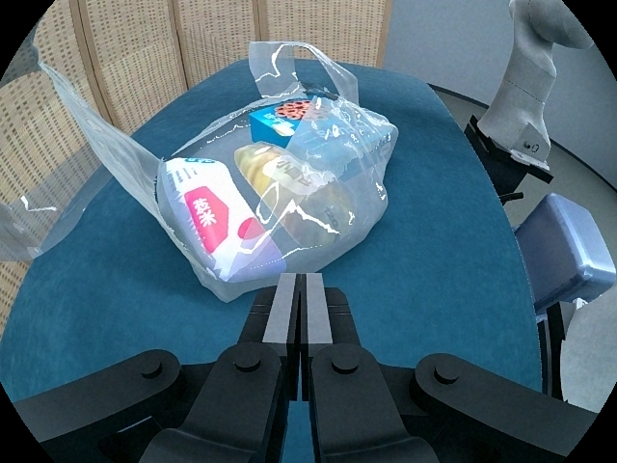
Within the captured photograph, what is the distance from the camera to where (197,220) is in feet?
0.591

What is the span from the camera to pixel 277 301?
60 mm

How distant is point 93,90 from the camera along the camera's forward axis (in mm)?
416

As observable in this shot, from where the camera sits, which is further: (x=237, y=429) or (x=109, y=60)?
(x=109, y=60)

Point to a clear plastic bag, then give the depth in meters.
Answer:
[352,140], 0.238 meters

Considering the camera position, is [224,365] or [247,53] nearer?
[224,365]

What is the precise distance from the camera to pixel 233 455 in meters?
0.017

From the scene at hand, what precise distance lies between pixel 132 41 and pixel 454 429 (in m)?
1.079

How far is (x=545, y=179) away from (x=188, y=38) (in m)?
1.391

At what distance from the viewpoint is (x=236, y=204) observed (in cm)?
20.1

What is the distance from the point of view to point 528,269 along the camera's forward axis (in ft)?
1.081

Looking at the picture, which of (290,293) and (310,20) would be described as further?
(310,20)

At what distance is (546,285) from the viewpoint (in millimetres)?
272

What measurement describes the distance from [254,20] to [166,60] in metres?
0.481

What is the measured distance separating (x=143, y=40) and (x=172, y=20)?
8.07 inches

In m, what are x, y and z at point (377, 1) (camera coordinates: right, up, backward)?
(0.367, 1.225, -0.793)

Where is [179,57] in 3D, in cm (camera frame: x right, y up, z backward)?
(-59.1, 79.9, -76.3)

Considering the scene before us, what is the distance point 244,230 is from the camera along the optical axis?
0.186 metres
